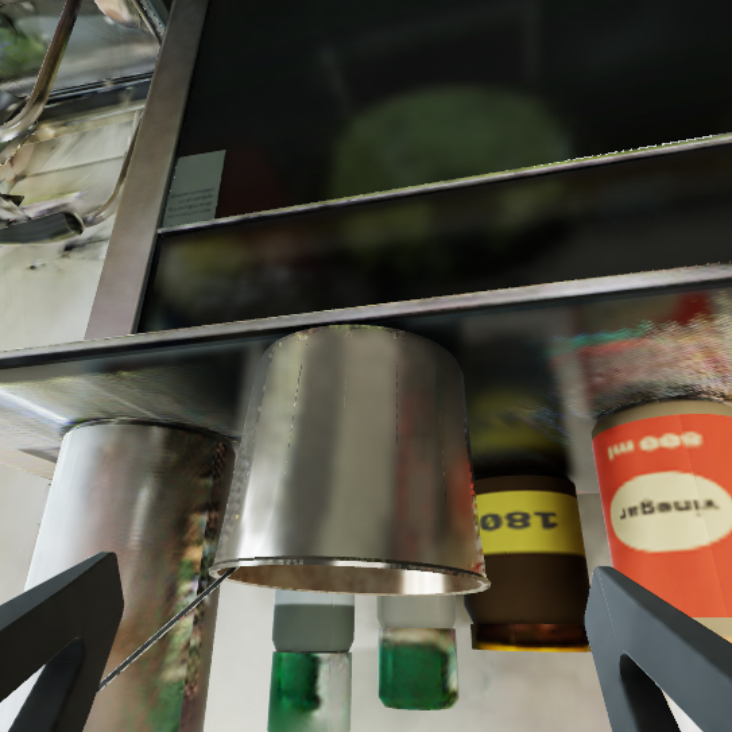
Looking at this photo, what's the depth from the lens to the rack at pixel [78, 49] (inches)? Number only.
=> 24.2
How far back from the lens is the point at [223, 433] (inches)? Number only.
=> 10.4
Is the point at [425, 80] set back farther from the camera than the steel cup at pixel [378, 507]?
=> yep
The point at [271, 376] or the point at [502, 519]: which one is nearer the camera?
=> point at [271, 376]
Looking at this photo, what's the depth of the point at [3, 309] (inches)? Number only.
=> 23.1
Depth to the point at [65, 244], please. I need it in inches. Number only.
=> 23.7
